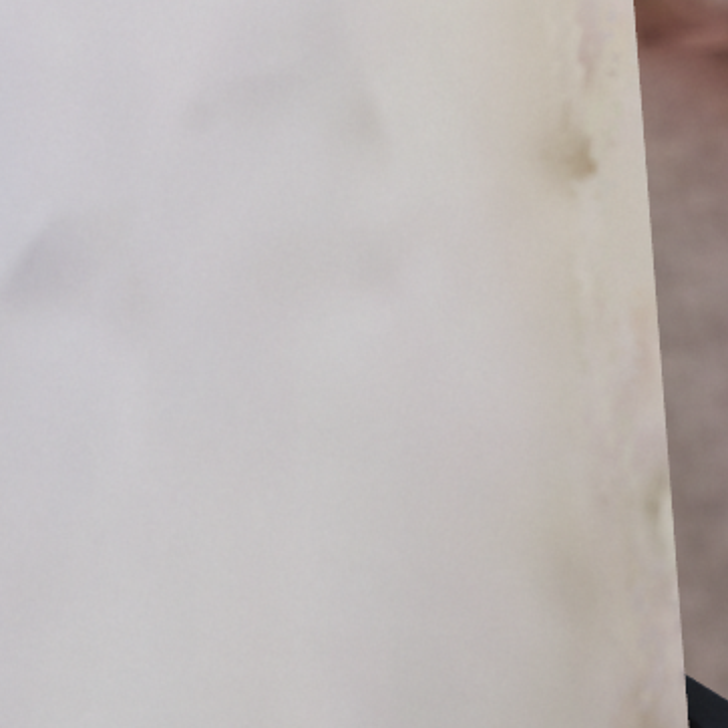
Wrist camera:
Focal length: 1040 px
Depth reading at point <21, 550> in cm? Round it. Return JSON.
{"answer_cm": 9}

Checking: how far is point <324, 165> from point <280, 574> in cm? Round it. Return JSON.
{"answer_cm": 4}

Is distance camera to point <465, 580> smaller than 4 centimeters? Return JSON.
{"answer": false}

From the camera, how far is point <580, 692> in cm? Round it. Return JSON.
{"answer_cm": 10}

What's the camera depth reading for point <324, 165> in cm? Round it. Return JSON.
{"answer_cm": 10}

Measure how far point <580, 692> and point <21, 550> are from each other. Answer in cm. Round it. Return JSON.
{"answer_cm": 5}

